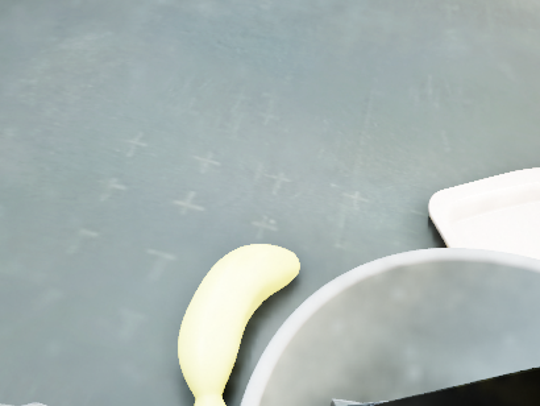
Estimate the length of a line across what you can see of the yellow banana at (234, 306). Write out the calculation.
True size ≈ 7.8 cm
Opposite edges: (194, 395), (264, 243)
Size in pixels = sqrt((264 - 194)^2 + (395 - 243)^2) = 167 px
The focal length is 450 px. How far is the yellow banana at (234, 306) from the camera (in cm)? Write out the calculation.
Distance = focal length * true size / size in pixels = 450 * 7.8 / 167 = 21.0 cm
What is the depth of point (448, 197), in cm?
26.1
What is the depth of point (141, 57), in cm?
36.6
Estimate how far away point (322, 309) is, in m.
0.113
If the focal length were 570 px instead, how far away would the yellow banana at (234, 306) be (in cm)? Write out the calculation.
Distance = focal length * true size / size in pixels = 570 * 7.8 / 167 = 26.6 cm
